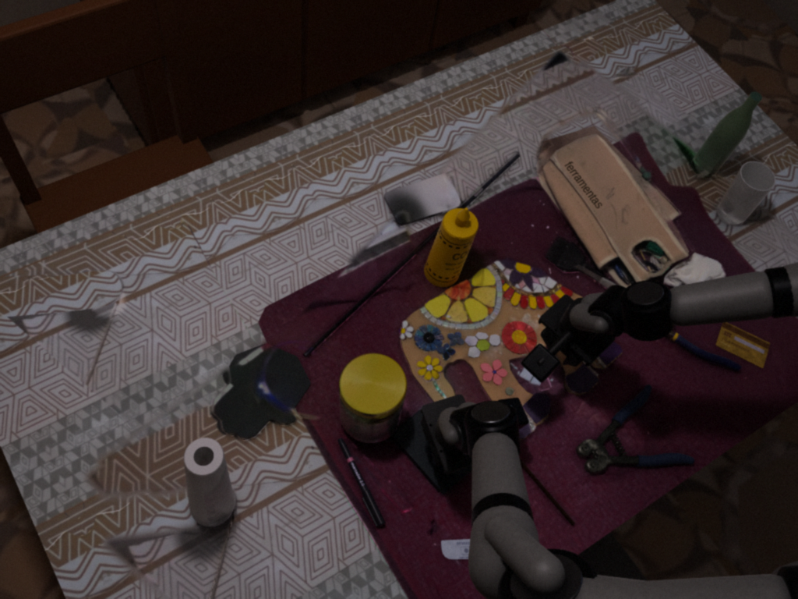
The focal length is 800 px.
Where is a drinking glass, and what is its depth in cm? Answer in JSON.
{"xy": [748, 190], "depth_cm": 141.7}
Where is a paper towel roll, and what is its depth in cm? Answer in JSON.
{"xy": [204, 496], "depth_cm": 104.7}
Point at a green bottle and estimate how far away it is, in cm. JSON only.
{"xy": [729, 136], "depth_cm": 143.8}
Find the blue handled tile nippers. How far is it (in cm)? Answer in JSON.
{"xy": [602, 455], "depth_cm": 124.4}
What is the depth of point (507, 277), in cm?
138.3
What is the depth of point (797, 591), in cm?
60.8
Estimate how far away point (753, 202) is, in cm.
143.7
